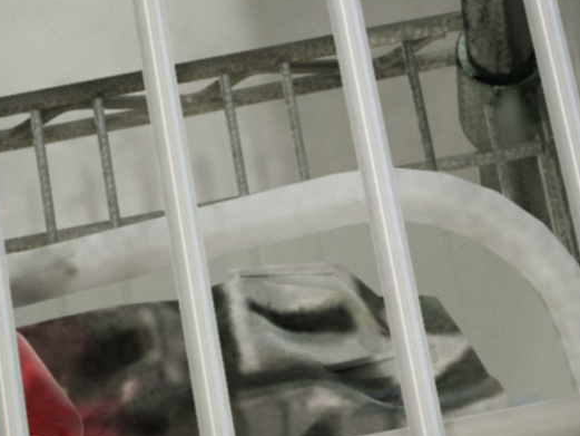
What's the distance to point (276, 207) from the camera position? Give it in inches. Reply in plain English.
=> It's about 32.4 inches away.
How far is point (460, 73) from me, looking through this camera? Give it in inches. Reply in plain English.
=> Point (460, 73) sits about 38.7 inches away.
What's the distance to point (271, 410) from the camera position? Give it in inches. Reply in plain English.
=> It's about 31.7 inches away.
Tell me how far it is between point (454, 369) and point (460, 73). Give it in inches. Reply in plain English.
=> Roughly 7.2 inches in a straight line.
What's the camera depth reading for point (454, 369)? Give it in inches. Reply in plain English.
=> Looks like 32.3 inches.
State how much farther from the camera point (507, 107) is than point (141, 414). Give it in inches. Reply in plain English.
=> It's 6.8 inches farther away.
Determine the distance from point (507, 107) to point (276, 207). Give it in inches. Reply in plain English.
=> 7.1 inches
